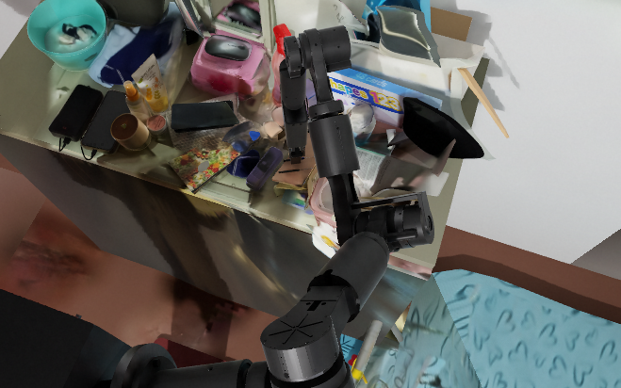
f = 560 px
Please tell me the depth of the pink plastic box at (209, 75) as seen from the camera.
roughly 4.5 feet

What is the distance between the camera and the floral notebook at (208, 168)?
roughly 4.3 feet

How far is the black power bank at (72, 124) from where the picture was taken?
roughly 4.4 feet

depth of the blue cloth at (121, 39)
roughly 4.7 feet

